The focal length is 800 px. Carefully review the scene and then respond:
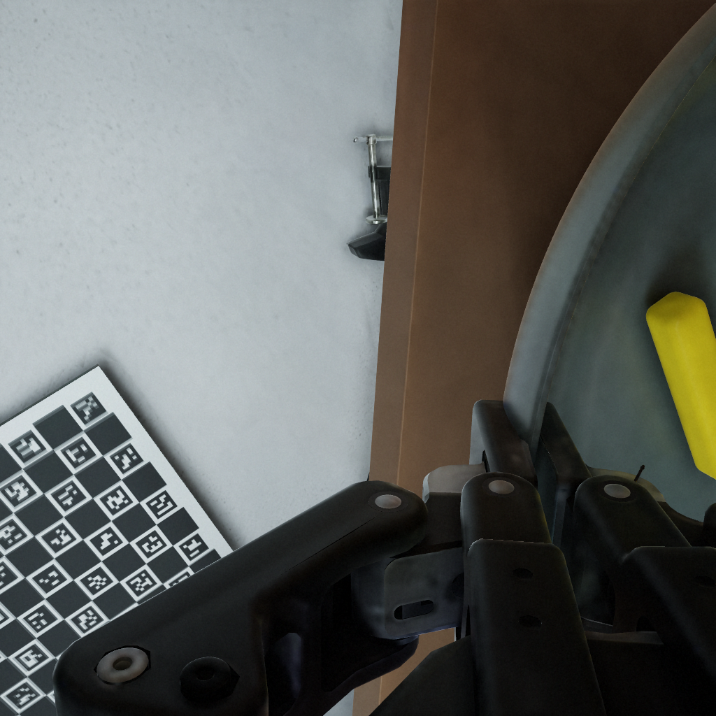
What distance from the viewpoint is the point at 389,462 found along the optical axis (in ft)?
0.817

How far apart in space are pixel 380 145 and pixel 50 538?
0.482 metres

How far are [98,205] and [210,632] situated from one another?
0.638 metres

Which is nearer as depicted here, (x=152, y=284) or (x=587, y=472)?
(x=587, y=472)

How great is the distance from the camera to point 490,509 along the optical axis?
118 millimetres

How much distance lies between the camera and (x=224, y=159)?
71.2cm

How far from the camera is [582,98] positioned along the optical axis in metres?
0.236

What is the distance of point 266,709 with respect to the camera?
83 millimetres

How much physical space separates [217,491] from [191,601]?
73.0 centimetres

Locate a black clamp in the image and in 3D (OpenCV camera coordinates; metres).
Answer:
(359, 248), at (0.002, -0.106, 0.771)

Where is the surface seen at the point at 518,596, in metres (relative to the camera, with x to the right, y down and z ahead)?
(0.018, 0.027, 0.091)

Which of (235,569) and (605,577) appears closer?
(235,569)

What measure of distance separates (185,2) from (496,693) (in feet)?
2.249

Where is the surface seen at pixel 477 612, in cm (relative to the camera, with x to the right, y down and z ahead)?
(1.4, 2.9, 9.0)

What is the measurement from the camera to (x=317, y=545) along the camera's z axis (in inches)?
4.24

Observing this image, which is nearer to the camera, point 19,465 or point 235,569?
point 235,569

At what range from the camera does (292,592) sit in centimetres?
10.0

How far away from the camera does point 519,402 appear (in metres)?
0.151
